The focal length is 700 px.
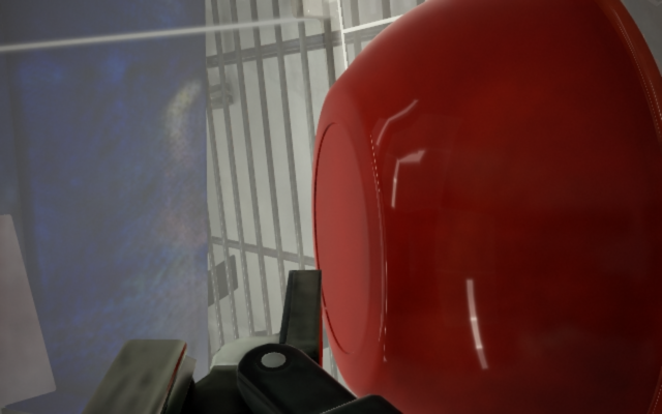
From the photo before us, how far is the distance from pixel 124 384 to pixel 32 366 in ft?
0.587

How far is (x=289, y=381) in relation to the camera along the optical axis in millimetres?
108

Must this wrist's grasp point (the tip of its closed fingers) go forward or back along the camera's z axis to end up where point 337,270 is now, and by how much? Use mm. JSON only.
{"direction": "forward", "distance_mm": 37}

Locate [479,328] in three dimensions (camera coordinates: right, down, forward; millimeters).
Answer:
(32, 26, 149)

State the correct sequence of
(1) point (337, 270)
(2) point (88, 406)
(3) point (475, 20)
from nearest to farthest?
(2) point (88, 406), (3) point (475, 20), (1) point (337, 270)

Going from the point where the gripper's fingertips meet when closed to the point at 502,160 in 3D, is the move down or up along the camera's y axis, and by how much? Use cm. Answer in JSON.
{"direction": "up", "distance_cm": 3.0}

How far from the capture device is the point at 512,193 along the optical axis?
14.4 centimetres

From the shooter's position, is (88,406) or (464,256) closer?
(88,406)

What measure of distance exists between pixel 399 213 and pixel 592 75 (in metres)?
0.050

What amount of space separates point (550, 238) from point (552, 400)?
0.120 feet

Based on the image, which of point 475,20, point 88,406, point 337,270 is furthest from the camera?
point 337,270

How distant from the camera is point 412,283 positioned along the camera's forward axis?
0.155m

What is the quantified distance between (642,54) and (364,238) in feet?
0.245

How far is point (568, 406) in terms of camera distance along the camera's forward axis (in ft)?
0.494

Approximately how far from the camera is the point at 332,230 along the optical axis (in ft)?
0.685

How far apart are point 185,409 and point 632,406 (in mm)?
97

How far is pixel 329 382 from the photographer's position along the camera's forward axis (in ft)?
0.351

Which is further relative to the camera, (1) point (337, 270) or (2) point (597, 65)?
(1) point (337, 270)

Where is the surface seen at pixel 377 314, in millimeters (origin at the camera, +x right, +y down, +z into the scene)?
(11, 26, 167)

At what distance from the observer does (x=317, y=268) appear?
234mm

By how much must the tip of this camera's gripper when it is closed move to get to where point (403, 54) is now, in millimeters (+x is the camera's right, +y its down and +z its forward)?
(-16, -58, 4)

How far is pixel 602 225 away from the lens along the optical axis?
14.0 centimetres

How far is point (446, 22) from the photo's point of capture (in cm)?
17.1

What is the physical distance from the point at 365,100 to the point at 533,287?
0.062 m

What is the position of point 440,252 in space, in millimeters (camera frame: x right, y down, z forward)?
(24, 10, 151)

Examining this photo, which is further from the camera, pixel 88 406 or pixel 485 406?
pixel 485 406

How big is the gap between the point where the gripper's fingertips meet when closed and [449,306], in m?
0.019
